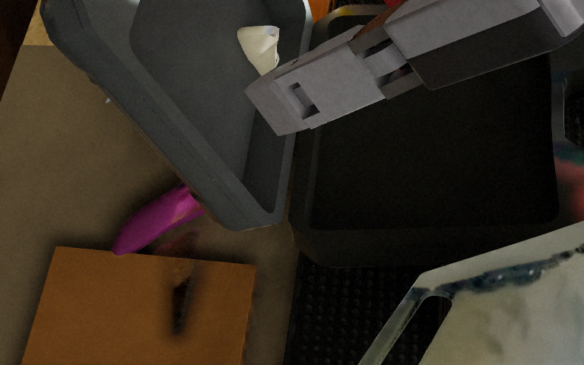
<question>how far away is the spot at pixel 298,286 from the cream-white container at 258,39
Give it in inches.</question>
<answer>8.3</answer>
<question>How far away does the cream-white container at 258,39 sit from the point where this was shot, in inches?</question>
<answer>40.6</answer>
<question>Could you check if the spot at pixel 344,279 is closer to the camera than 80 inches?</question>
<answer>yep</answer>
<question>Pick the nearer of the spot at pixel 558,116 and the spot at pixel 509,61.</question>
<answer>spot at pixel 509,61</answer>
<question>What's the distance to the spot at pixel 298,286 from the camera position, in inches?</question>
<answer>38.4</answer>
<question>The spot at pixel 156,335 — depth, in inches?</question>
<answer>37.3</answer>
